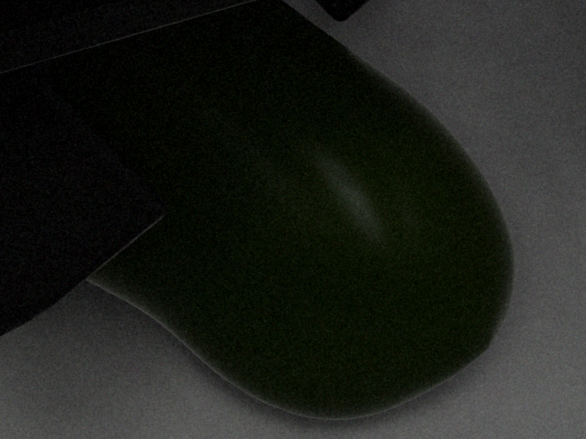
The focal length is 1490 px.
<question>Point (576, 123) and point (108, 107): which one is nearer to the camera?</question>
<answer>The nearer one is point (108, 107).</answer>
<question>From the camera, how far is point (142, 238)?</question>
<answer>Somewhere near 18.7 cm.</answer>
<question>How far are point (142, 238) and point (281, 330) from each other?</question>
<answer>Close to 2.1 cm.</answer>
